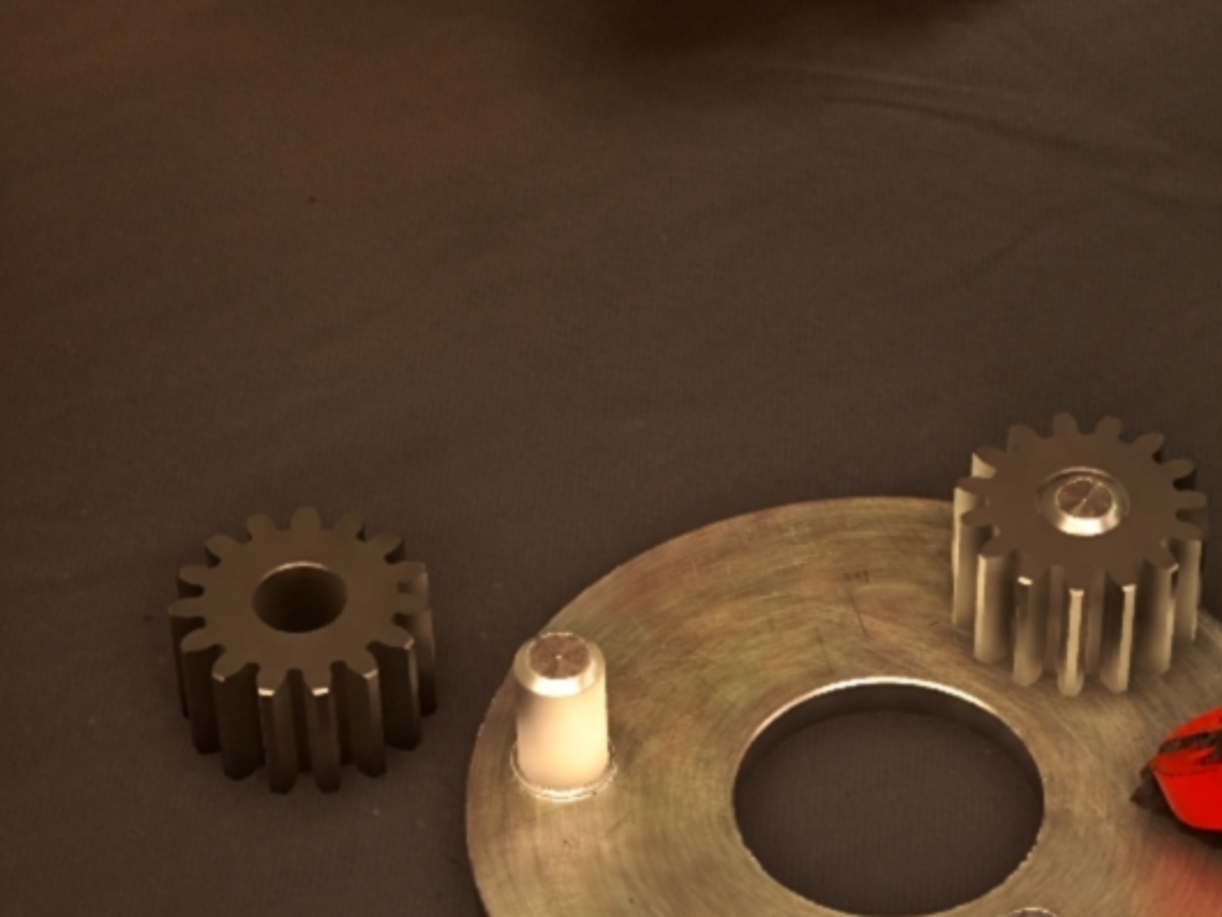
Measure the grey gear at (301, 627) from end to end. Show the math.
Actual size ≈ 4.5 cm
Edges: (289, 529), (324, 794)
Size in pixels = sqrt((324 - 289)^2 + (794 - 529)^2) = 267 px
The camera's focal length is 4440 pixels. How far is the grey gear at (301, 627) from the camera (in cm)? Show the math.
Depth = focal length * actual size / size in pixels = 4440 * 4.5 / 267 = 74.8 cm
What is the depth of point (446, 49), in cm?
86.9
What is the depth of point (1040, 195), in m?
0.841
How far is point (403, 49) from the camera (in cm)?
86.8
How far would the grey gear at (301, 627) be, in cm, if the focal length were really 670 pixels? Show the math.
Depth = focal length * actual size / size in pixels = 670 * 4.5 / 267 = 11.3 cm
